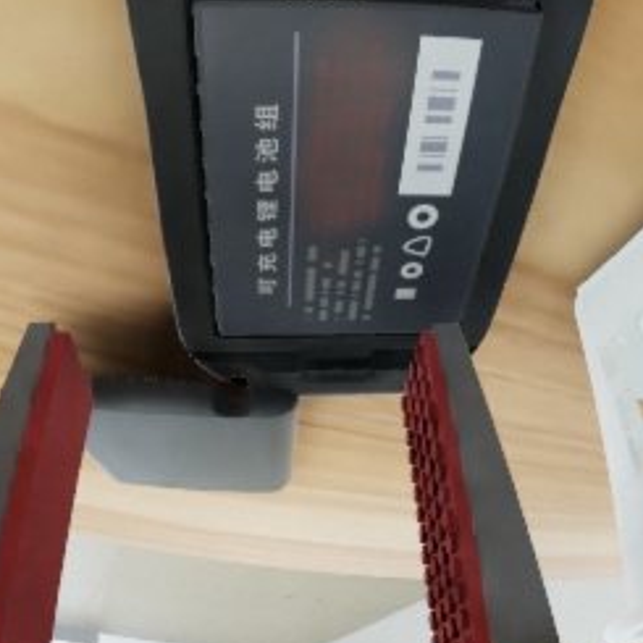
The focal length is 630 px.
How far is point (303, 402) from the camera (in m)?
0.185
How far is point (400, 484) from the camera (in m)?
0.225
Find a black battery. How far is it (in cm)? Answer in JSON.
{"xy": [316, 140], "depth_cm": 10.0}
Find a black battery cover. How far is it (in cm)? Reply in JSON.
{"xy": [153, 421], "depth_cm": 14.2}
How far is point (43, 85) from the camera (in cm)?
11.2
